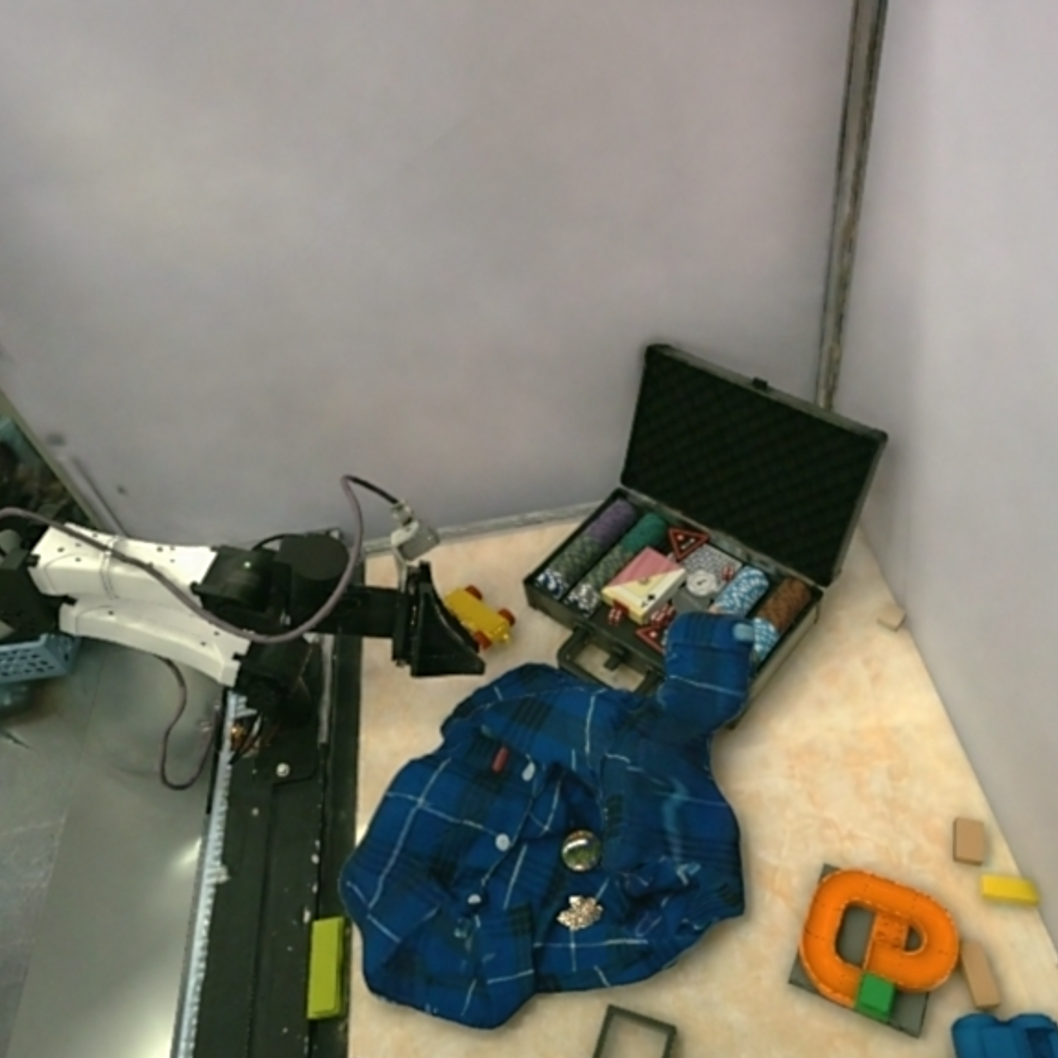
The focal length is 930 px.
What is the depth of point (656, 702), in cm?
104.4
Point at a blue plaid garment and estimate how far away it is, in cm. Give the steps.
Position in the image: (495, 894)
Opposite edges: (341, 901), (714, 780)
Span in the image = √((714 - 341)² + (901 - 780)²) = 392 px
True span ≈ 41.4 cm
Depth = focal length · true span / span in the image = 930 · 41.4 / 392 = 98.2 cm
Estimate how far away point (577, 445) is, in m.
1.344
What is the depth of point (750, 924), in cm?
96.3
